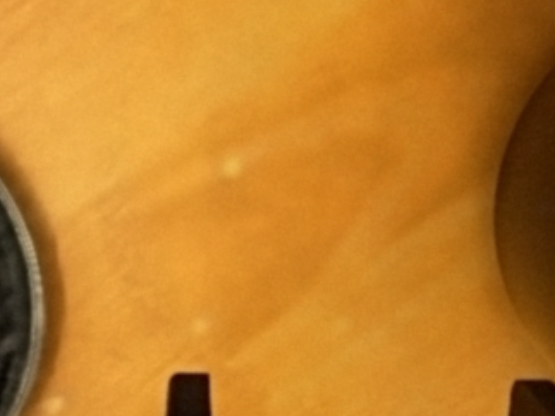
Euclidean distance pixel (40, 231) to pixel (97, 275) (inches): 1.0
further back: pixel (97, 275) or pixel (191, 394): pixel (97, 275)
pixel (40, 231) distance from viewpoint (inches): 12.7
